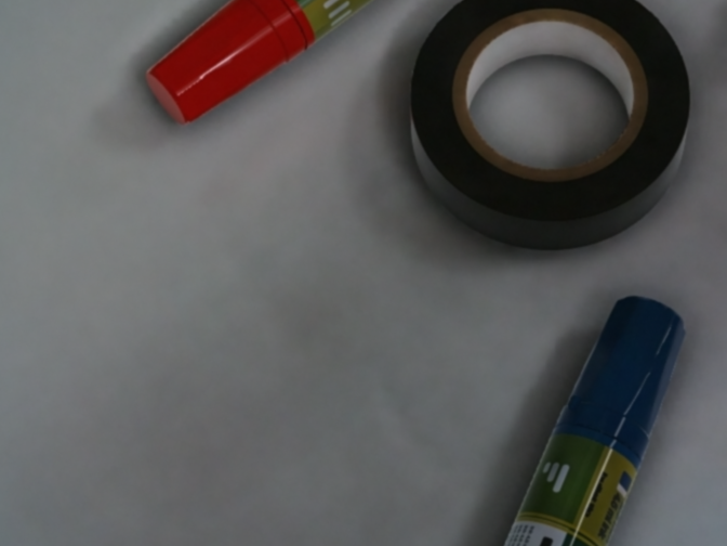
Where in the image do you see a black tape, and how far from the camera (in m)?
[619, 192], 0.537 m

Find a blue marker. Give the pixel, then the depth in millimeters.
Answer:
[571, 499], 505 millimeters

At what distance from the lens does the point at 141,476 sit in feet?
1.744

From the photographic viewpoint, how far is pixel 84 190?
0.560 metres

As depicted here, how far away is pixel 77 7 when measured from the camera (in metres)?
0.579

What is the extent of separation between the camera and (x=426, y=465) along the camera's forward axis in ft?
1.740

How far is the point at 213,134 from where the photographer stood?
564 mm

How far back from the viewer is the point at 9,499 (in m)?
0.531

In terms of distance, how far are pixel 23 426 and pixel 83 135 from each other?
71 millimetres

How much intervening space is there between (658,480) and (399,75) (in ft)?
0.369

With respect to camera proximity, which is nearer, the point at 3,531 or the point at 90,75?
the point at 3,531

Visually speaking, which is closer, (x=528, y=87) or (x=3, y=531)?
(x=3, y=531)

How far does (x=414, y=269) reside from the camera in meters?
0.549

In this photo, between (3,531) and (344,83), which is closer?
(3,531)

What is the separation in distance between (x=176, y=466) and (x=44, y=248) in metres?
0.060

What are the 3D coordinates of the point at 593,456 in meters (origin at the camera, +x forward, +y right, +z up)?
(0.508, 0.047, -0.038)

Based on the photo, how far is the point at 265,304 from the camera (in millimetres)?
547

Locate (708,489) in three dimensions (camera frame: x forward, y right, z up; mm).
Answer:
(526, 73, -46)

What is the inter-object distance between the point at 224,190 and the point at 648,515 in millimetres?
120
